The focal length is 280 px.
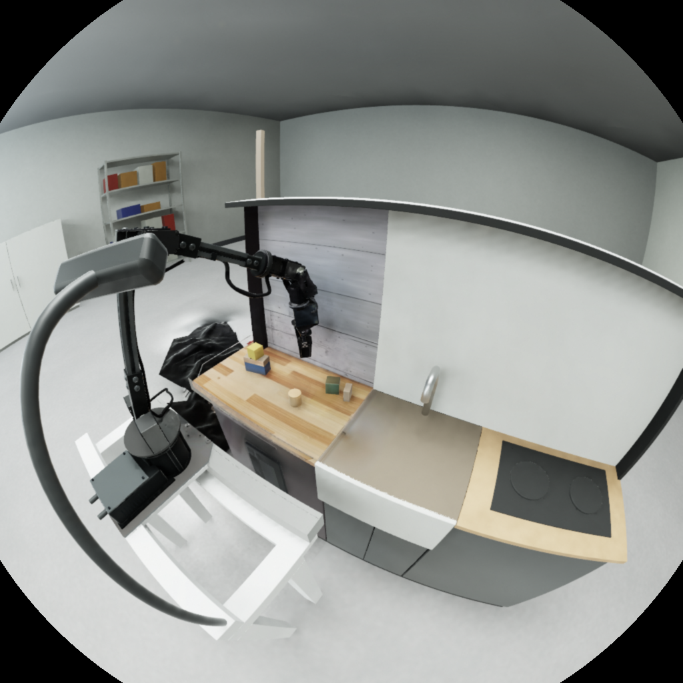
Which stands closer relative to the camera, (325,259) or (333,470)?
(333,470)

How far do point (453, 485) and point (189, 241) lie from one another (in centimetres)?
55.5

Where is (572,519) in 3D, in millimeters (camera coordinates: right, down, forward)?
(408, 315, 299)

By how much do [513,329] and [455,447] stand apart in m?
0.247

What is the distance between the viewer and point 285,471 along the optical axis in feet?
1.943

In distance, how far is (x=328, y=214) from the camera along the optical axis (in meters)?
0.501

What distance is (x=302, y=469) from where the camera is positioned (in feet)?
1.779

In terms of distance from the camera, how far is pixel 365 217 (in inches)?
18.39

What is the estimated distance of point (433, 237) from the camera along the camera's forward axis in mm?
419

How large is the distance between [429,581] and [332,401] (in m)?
0.610

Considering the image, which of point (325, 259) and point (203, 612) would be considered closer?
point (203, 612)

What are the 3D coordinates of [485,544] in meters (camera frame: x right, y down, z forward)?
(0.263, 0.370, 0.366)

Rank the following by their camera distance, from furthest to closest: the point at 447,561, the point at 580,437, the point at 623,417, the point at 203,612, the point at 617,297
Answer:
the point at 447,561 > the point at 580,437 > the point at 623,417 > the point at 617,297 > the point at 203,612

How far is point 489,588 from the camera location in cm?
44.2

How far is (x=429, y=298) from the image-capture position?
471mm

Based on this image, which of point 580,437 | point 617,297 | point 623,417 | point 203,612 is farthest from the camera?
point 580,437

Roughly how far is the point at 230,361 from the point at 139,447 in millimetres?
400

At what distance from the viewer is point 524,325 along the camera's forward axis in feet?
1.305

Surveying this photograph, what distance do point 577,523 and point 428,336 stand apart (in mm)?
468

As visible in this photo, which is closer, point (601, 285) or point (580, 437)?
point (601, 285)

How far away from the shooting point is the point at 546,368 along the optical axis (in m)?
0.402

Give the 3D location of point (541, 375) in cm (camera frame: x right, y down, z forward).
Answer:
(36.1, 6.2, 41.2)

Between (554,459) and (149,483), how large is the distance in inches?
29.07
